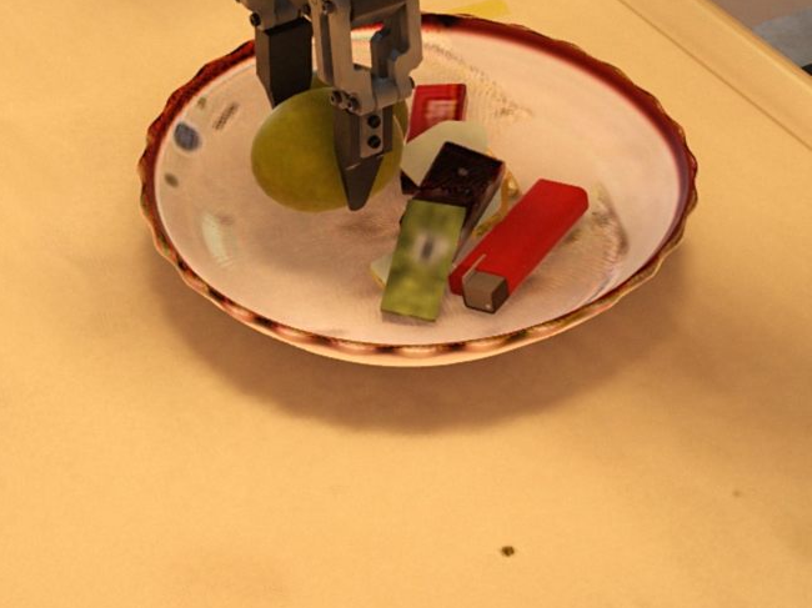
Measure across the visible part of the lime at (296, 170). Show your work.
Real size ~ 4.6 cm
Endpoints: (288, 99), (302, 213)
Apparent size = sqrt((302 - 288)**2 + (213 - 99)**2) = 115 px
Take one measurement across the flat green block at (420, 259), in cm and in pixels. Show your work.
Real size ~ 2.4 cm
Endpoints: (393, 252), (450, 267)
Apparent size = sqrt((450 - 393)**2 + (267 - 252)**2) = 59 px
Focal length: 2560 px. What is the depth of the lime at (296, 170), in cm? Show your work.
Distance = focal length * real size / apparent size = 2560 * 4.6 / 115 = 102.4 cm
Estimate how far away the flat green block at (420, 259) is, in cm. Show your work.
Distance = focal length * real size / apparent size = 2560 * 2.4 / 59 = 104.1 cm
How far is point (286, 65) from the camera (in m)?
1.046
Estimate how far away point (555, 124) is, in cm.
113.1
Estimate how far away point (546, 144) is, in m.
1.125
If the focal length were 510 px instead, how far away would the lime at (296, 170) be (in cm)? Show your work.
Distance = focal length * real size / apparent size = 510 * 4.6 / 115 = 20.4 cm
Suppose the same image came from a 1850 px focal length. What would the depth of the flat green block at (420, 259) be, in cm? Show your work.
Distance = focal length * real size / apparent size = 1850 * 2.4 / 59 = 75.3 cm
